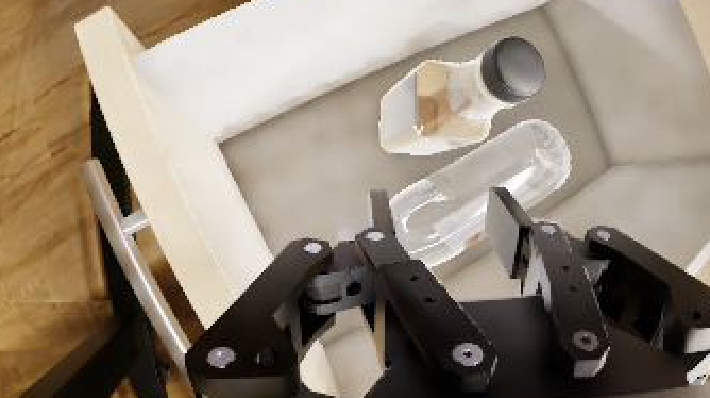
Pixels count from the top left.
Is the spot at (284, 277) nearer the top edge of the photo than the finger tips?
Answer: No
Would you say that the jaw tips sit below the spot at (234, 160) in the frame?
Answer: Yes
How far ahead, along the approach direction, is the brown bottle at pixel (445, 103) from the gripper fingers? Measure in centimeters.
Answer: 13.1 centimeters
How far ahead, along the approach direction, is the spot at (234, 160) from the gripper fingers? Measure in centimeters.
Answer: 22.6 centimeters
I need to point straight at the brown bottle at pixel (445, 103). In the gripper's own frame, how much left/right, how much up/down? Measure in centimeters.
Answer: Right by 3.0 centimeters, up by 2.0 centimeters
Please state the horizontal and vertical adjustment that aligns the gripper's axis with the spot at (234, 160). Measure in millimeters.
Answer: Left by 152 millimeters, down by 56 millimeters
